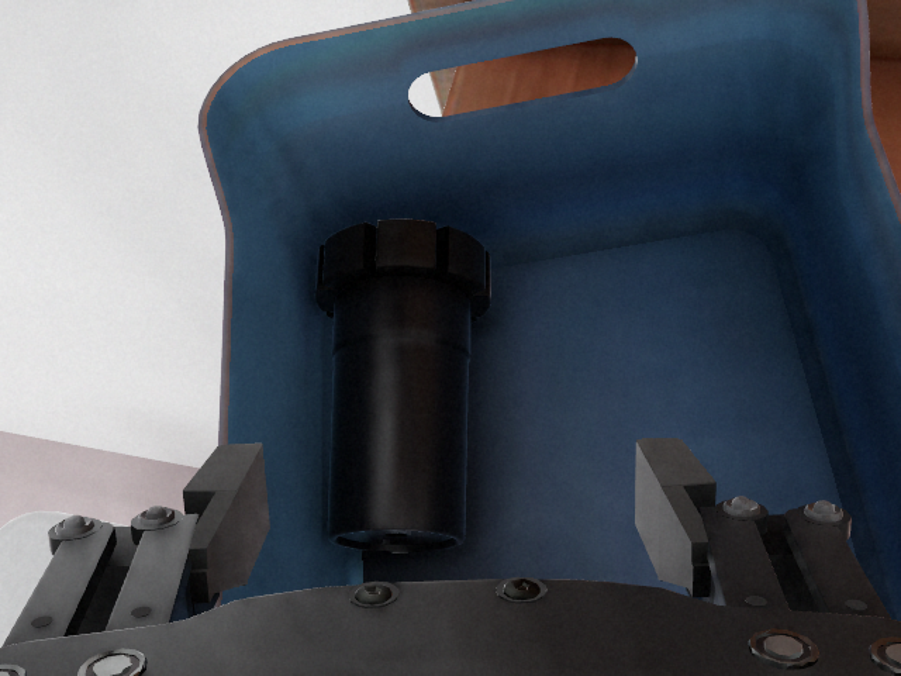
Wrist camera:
Measured left/right from the fingertips, pixel x=687, y=6 sits 6 cm to the right.
The lateral move that lines the hand up with pixel x=748, y=78 is 9 cm to the right.
The side of the gripper that pixel x=849, y=427 is on is the right.
To be level with pixel x=687, y=6, the gripper must still advance 13 cm.
The gripper's vertical error to pixel x=687, y=6, expressed in its own frame, is 9 cm up.
